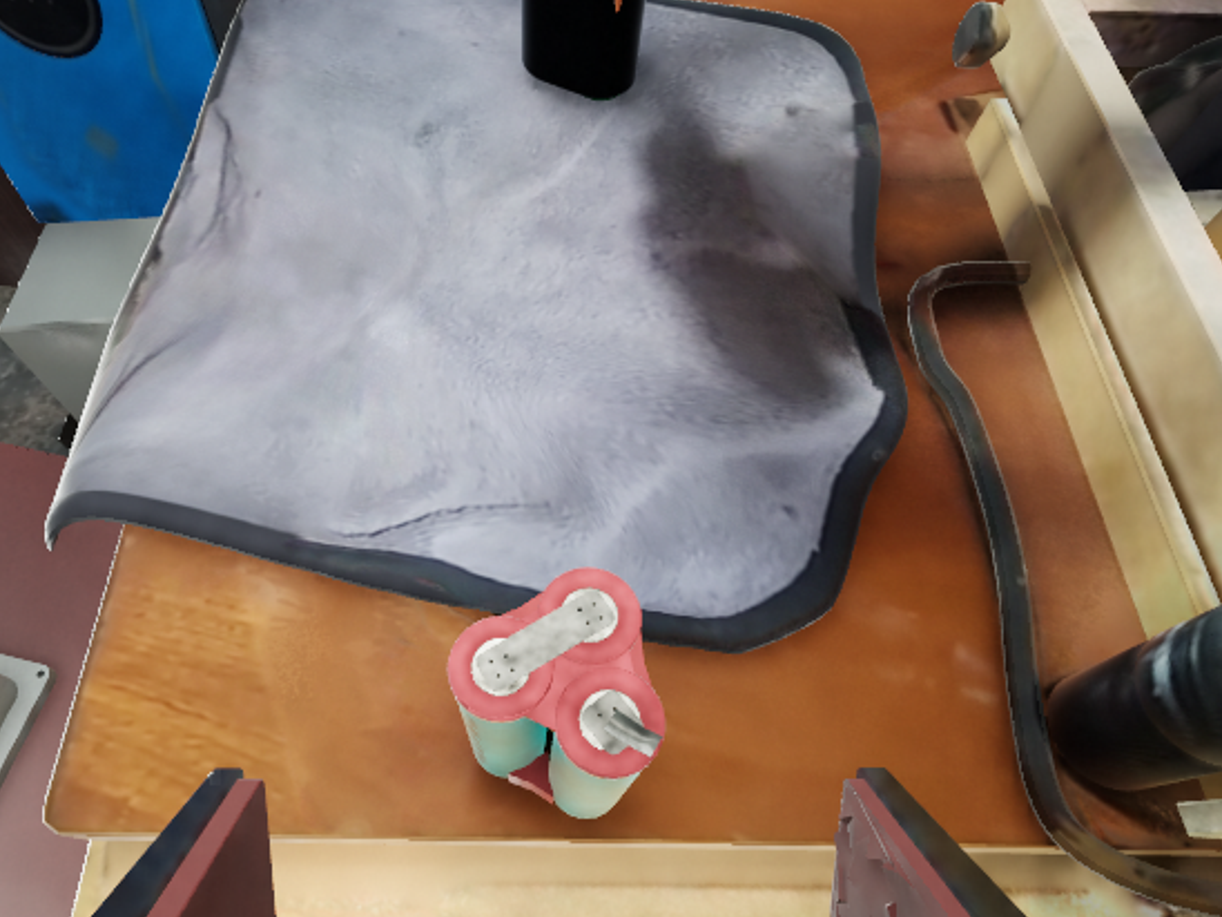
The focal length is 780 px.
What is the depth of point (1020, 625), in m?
0.20
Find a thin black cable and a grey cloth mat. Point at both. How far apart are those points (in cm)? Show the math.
Thin black cable: at (930, 353), depth: about 24.3 cm
Grey cloth mat: at (652, 255), depth: about 26.3 cm
Difference across the image: about 9.2 cm
Depth difference = 26.3 - 24.3 = 2.0 cm
Total distance = sqrt(difference across the image^2 + depth difference^2) = sqrt(9.2^2 + 2.0^2) = 9.4 cm
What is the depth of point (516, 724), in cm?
13.9
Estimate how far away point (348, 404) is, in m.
0.24
